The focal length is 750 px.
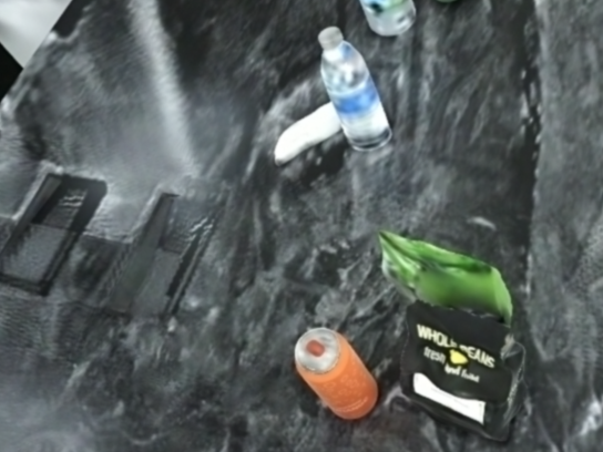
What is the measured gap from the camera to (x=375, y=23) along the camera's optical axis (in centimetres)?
125.3

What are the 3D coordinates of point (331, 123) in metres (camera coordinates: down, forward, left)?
(-0.161, 1.188, -0.048)

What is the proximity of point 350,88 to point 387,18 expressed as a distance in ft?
0.770

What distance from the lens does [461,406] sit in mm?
852

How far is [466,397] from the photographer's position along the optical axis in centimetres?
83.5

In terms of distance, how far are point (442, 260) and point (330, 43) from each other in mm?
361

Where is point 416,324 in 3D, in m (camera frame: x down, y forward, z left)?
(0.109, 0.843, -0.127)

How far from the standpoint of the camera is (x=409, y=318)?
0.846 metres

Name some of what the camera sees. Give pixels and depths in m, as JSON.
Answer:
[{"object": "large black bag", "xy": [440, 375], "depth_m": 0.841}, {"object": "orange drink can", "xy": [322, 367], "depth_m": 0.834}, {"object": "water bottle", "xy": [350, 90], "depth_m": 1.062}]

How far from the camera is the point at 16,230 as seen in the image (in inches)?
52.02

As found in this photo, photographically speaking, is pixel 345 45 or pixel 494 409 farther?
pixel 345 45

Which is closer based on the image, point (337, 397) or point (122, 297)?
point (337, 397)

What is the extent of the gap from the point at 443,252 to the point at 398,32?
1.876 ft

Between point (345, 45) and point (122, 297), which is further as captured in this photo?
point (122, 297)

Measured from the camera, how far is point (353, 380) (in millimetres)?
866

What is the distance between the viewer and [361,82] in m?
1.061

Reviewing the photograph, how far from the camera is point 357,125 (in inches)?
44.05

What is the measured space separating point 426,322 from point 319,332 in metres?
0.119
